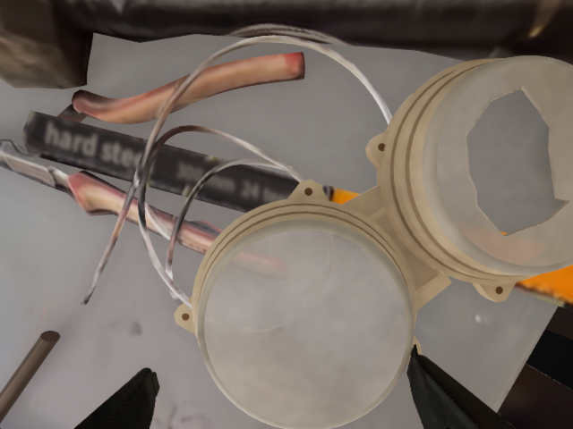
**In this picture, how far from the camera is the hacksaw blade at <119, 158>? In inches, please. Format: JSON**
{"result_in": 4.7}

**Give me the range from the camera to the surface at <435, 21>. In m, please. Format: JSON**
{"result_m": 0.099}

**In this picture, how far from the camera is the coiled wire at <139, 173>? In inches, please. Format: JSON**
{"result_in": 4.4}

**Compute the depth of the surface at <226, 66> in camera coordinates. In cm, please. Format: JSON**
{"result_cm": 11.5}

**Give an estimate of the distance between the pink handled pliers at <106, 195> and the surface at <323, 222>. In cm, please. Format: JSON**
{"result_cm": 10.8}

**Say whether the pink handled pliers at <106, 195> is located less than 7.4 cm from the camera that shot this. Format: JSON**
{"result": false}

